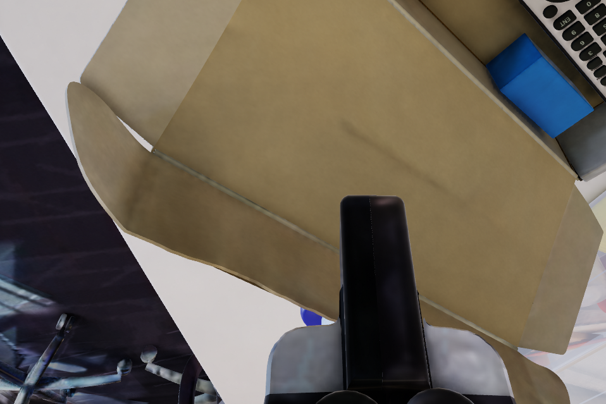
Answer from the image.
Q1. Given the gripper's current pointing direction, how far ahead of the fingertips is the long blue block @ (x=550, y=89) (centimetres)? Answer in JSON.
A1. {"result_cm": 17}

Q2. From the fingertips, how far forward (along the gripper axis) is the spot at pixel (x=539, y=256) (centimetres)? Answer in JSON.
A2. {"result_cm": 12}

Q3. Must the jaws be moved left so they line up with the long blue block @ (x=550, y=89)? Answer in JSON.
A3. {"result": false}

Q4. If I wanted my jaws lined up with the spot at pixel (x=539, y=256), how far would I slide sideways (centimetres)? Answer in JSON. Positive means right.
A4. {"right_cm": 12}

